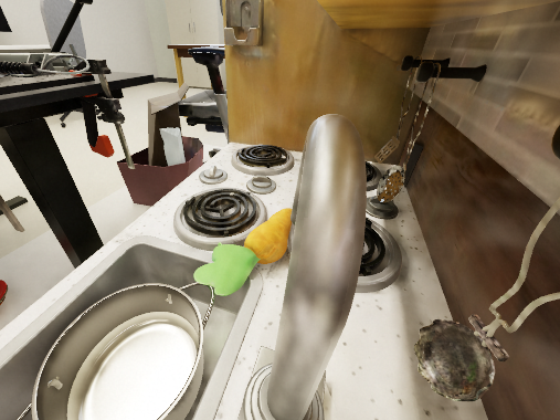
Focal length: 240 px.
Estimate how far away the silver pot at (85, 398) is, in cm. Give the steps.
True size: about 12.9 cm
Edges: (53, 344), (185, 417)
Apparent size = sqrt((185 - 53)^2 + (417 - 344)^2) = 151 px
Distance = focal length * true size / apparent size = 240 * 12.9 / 151 = 20.5 cm
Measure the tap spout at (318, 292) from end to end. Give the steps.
True size: about 11.8 cm
Edges: (301, 419), (342, 115)
Apparent size = sqrt((342 - 301)^2 + (419 - 115)^2) = 307 px
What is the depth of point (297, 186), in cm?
13.9
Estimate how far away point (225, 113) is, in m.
1.153
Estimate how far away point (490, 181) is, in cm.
20.5
